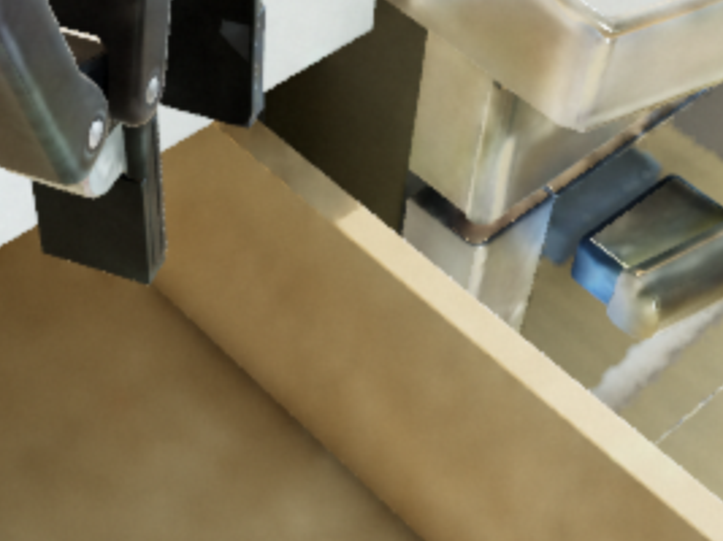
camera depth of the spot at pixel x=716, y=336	748 mm.
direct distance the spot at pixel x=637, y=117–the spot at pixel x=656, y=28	106 mm.
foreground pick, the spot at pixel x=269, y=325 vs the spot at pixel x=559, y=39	The spot at pixel x=559, y=39.
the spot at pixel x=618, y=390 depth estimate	688 mm.
